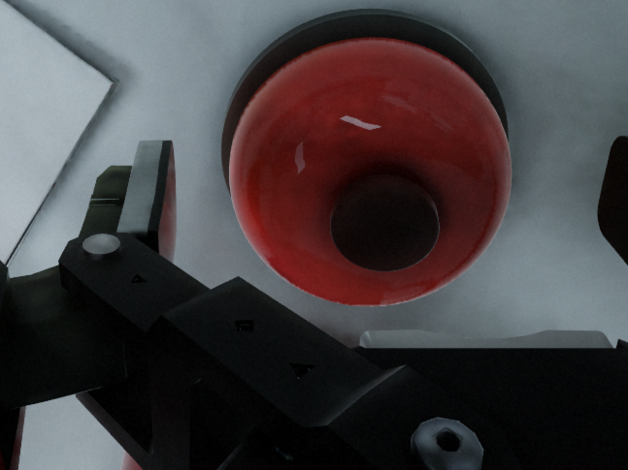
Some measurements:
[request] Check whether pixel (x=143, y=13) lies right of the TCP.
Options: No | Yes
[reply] No
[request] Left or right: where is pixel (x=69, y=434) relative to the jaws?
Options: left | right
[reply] left
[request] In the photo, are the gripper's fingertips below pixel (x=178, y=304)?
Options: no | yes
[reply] no
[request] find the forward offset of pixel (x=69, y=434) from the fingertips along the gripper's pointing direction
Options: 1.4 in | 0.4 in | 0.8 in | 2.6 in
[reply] 1.4 in
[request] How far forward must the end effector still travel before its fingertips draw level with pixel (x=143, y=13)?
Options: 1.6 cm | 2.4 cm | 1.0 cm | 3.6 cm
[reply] 3.6 cm
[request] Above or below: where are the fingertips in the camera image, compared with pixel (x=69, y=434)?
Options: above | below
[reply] above
